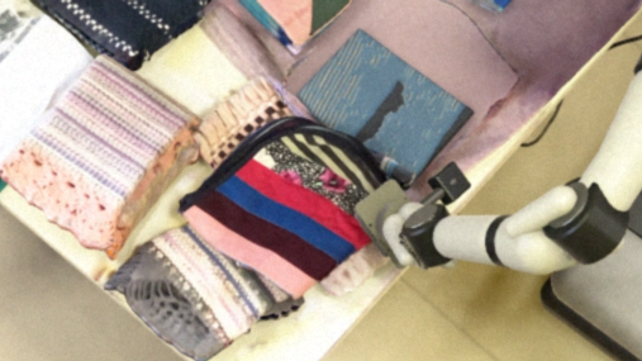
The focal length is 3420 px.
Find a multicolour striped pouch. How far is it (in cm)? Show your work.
Location: (299, 200)
Edges: (233, 260), (359, 141)
Size in the image = √((359 - 233)² + (260 - 141)²) = 173 px
Physical size ≈ 23.6 cm
Depth = focal length × physical size / size in the image = 3420 × 23.6 / 173 = 466.5 cm
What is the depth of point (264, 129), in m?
4.58
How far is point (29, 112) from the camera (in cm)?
463.5
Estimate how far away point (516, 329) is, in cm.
530.1
